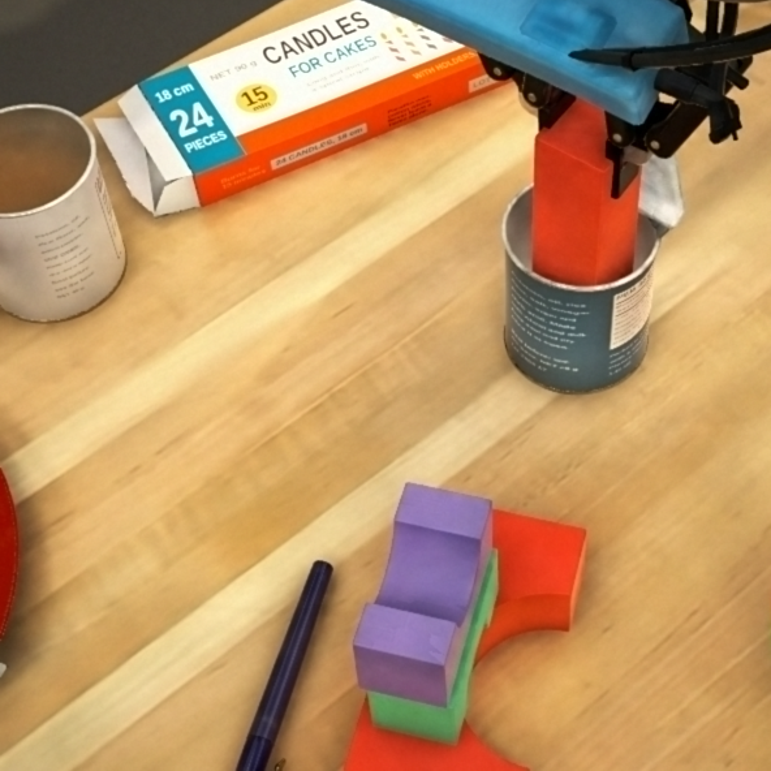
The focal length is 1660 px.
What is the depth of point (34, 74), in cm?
244.3
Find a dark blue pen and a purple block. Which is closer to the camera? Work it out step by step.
Dark blue pen: at (302, 619), depth ≈ 75.2 cm
Purple block: at (414, 585), depth ≈ 67.3 cm
Compare the depths: 67.3 < 75.2
Closer: purple block
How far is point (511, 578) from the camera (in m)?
0.74
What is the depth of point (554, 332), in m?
0.81
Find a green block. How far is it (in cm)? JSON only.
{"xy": [410, 718], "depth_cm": 67.8}
